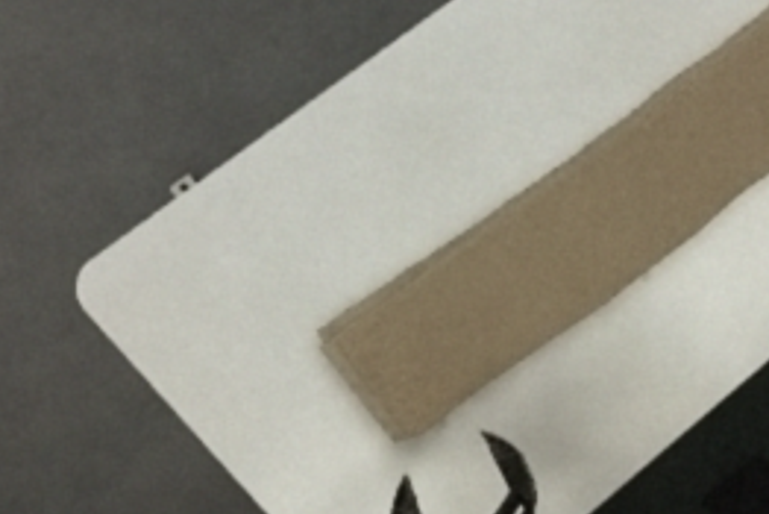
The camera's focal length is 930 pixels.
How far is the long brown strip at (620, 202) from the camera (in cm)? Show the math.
Physical size ≈ 16.7 cm
Edges: (582, 150), (662, 260)
Size in pixels = sqrt((662 - 582)^2 + (260 - 150)^2) = 136 px
Distance from the camera = focal length * physical size / size in pixels = 930 * 16.7 / 136 = 114.2 cm
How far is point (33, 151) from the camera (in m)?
1.643
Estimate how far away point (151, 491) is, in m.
1.761
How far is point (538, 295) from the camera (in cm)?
108.9
